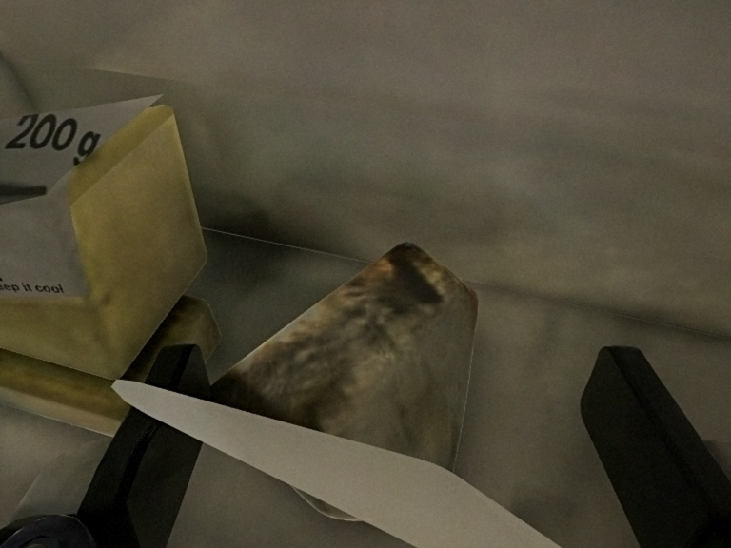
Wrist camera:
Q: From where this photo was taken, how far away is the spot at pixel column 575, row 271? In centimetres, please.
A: About 14.6 centimetres from the camera.
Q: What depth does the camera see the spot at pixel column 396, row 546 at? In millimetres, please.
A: 109 millimetres.
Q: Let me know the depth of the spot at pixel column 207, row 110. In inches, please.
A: Close to 5.6 inches.
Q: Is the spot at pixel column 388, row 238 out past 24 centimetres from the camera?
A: nope
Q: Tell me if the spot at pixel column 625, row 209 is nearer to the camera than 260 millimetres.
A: yep
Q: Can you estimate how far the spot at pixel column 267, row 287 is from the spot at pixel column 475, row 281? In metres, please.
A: Around 0.073 metres, point to point.
